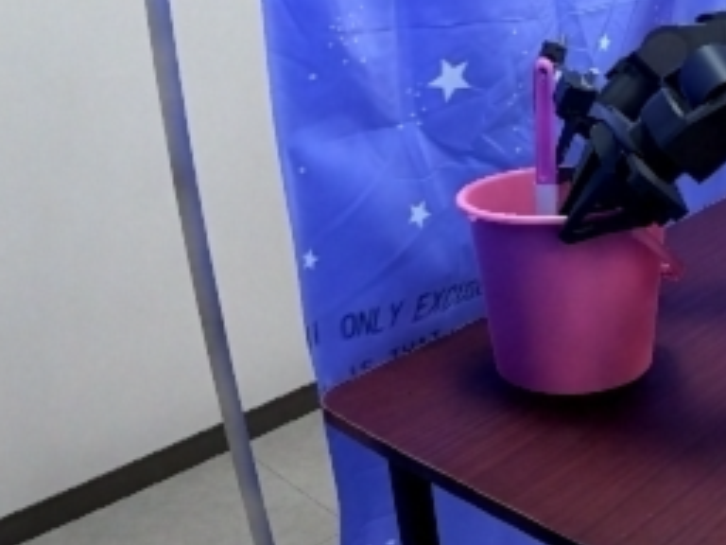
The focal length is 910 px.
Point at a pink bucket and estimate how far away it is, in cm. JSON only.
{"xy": [526, 271], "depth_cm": 79.1}
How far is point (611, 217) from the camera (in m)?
0.748
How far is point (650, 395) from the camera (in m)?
0.843
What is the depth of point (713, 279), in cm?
109.4
